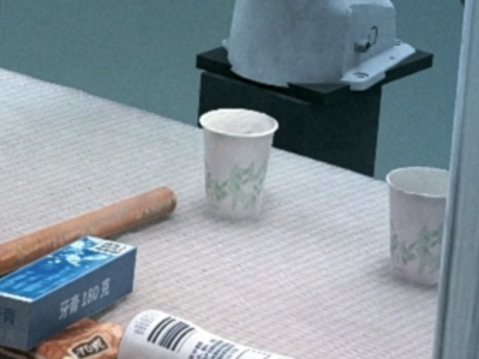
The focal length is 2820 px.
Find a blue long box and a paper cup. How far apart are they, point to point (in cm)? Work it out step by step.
Blue long box: at (79, 269), depth ≈ 233.7 cm
Paper cup: at (231, 199), depth ≈ 259.8 cm
Difference in the image plane ≈ 14.6 cm
Depth difference = 259.8 - 233.7 = 26.1 cm
Distance = √(difference in the image plane² + depth difference²) = √(14.6² + 26.1²) = 29.9 cm
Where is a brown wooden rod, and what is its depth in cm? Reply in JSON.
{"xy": [134, 215], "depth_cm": 256.2}
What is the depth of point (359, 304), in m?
2.439
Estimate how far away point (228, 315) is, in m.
2.400
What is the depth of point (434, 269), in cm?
248.3
